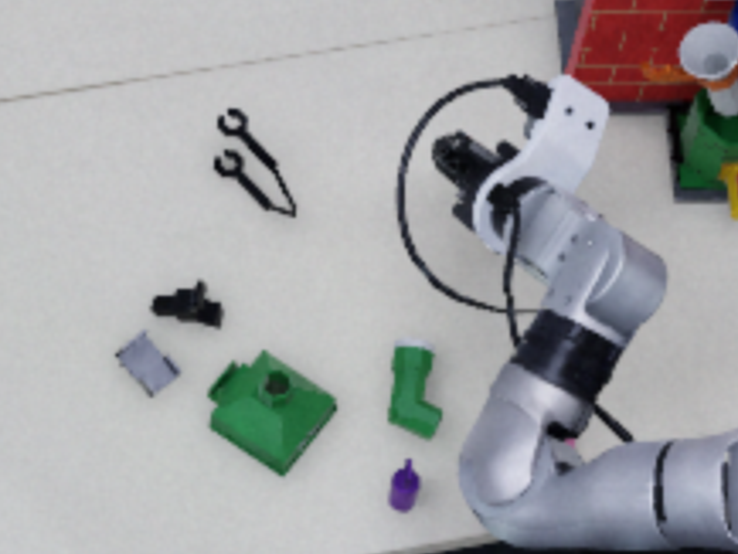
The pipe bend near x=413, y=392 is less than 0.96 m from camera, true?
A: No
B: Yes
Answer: A
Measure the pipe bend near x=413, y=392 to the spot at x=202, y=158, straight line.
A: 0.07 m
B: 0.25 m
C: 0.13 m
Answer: B
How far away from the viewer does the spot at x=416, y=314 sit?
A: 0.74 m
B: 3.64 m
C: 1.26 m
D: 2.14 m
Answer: D
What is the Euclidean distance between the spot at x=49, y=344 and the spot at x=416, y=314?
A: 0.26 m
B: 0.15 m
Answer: A
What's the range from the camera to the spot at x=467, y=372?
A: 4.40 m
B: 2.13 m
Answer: B
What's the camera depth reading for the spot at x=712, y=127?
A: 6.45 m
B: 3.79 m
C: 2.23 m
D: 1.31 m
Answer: C
